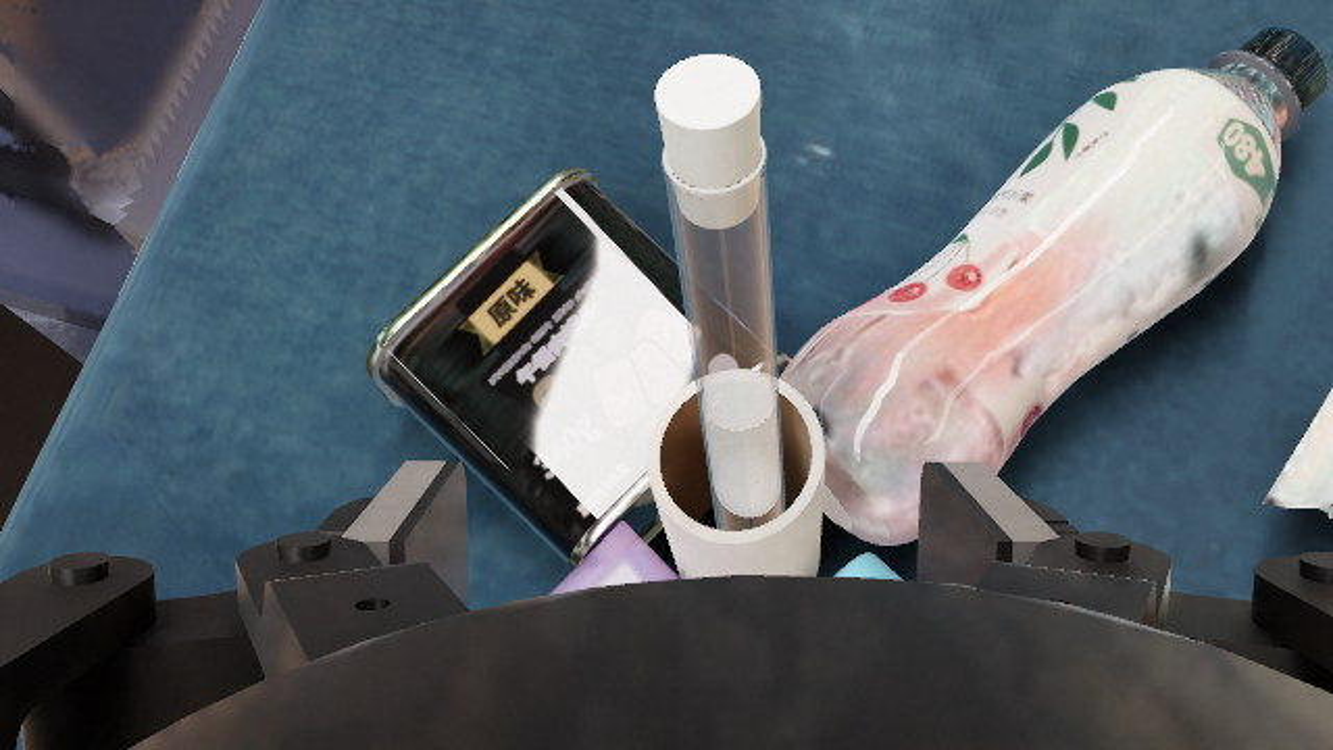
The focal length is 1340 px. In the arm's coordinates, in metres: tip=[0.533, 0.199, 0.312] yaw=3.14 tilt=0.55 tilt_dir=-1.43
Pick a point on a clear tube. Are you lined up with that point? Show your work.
Clear tube: at (744, 292)
Going straight down, the gripper lands at: (746, 732)
Error right in the picture ≈ 0.005 m
Error up in the picture ≈ 0.078 m
Picture right, in the arm's axes = (cos(yaw), sin(yaw)) = (cos(3.14), sin(3.14)) = (-1.000, 0.002)
Picture up, in the arm's axes = (-sin(yaw), cos(yaw)) = (-0.002, -1.000)
Move = error right × picture right + error up × picture up = 0.005 × (-1.000, 0.002) + 0.078 × (-0.002, -1.000) = (-0.005, -0.078) m
New position = tip + move = (0.533, 0.199) + (-0.005, -0.078) = (0.528, 0.121) m
Length of the move = √((-0.005)² + (-0.078)²) = 0.078 m
Lined up (within 0.02 m)? 0.078 ≥ 0.02, so no
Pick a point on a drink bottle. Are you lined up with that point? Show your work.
Drink bottle: at (1175, 201)
Going straight down, the gripper lands at: (746, 732)
Error right in the picture ≈ 0.129 m
Error up in the picture ≈ 0.147 m
Picture right, in the arm's axes = (cos(yaw), sin(yaw)) = (cos(3.14), sin(3.14)) = (-1.000, 0.002)
Picture up, in the arm's axes = (-sin(yaw), cos(yaw)) = (-0.002, -1.000)
Move = error right × picture right + error up × picture up = 0.129 × (-1.000, 0.002) + 0.147 × (-0.002, -1.000) = (-0.129, -0.147) m
New position = tip + move = (0.533, 0.199) + (-0.129, -0.147) = (0.404, 0.052) m
Length of the move = √((-0.129)² + (-0.147)²) = 0.196 m
Lined up (within 0.02 m)? 0.196 ≥ 0.02, so no
